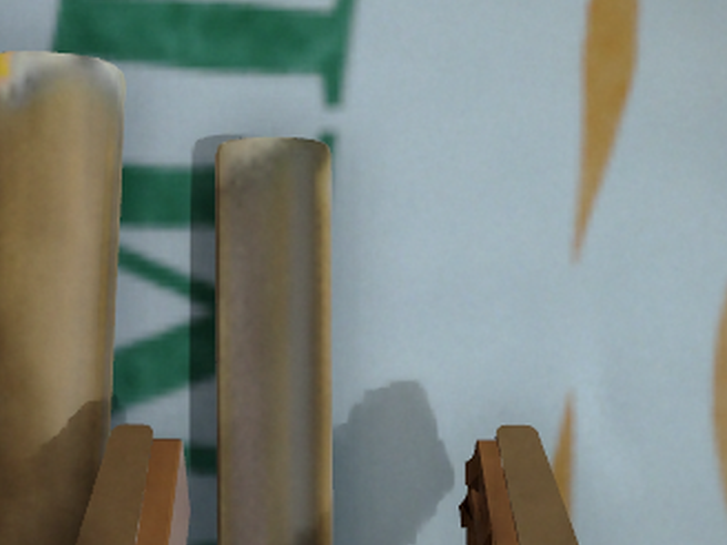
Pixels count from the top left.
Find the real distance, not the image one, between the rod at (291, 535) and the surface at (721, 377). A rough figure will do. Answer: 2 inches or so.
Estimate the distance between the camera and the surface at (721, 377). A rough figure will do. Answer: About 5 inches.
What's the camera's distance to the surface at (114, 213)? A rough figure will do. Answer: I'd say 4 inches.
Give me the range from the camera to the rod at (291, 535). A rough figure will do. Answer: Looks like 4 inches.
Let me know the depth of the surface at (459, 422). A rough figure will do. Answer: Roughly 5 inches.
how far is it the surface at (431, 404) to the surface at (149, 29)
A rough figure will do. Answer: They're about 2 inches apart.
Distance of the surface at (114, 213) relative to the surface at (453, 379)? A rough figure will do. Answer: approx 2 inches
